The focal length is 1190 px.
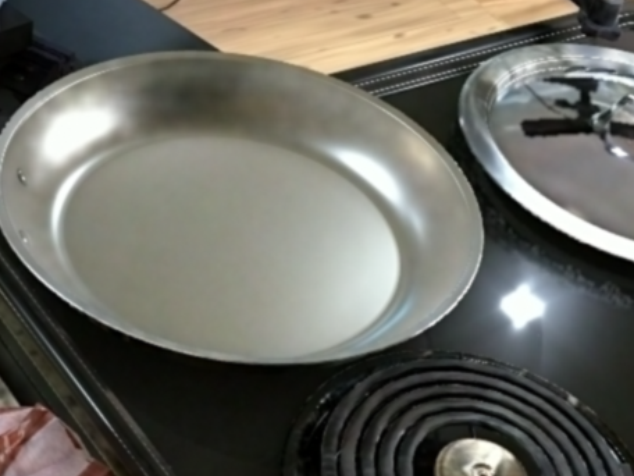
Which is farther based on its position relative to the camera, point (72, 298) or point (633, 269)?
point (633, 269)

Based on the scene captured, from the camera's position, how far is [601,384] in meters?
0.784

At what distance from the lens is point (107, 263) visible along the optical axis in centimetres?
75.5

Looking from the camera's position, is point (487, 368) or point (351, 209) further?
point (351, 209)

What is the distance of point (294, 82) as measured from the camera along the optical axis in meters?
0.890

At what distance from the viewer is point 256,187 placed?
2.761 feet

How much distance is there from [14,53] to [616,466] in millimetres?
709

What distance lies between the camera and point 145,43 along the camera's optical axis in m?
1.233

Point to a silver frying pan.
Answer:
[212, 198]

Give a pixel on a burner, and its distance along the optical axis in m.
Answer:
[484, 475], 0.682 m

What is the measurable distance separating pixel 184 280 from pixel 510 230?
0.272m

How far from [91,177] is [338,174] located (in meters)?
0.178

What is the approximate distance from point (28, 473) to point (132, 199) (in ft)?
0.784

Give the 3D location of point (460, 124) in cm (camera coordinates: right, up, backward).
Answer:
(11.6, 9.1, -95.2)

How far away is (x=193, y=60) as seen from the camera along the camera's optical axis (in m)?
0.876

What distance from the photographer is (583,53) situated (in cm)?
107.7

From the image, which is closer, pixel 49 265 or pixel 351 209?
pixel 49 265

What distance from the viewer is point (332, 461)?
66.9 cm

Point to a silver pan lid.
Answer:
(611, 184)

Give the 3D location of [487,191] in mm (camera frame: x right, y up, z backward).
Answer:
(134, 37, -929)
